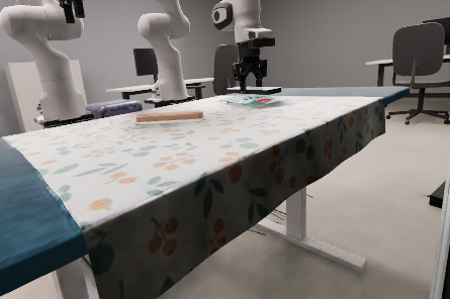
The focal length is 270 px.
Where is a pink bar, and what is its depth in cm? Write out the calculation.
Position in the image: (158, 116)
Edge pixels: (135, 118), (203, 114)
Size in the image = √((203 − 135)² + (118 − 114)²) = 68 px
True size ≈ 19.2 cm
Distance = focal length × true size / size in the image = 270 × 19.2 / 68 = 76.2 cm
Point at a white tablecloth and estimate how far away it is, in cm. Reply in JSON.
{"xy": [141, 248], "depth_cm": 28.7}
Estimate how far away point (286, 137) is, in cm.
48.0
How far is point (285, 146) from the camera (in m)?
0.472
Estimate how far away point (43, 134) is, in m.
0.750
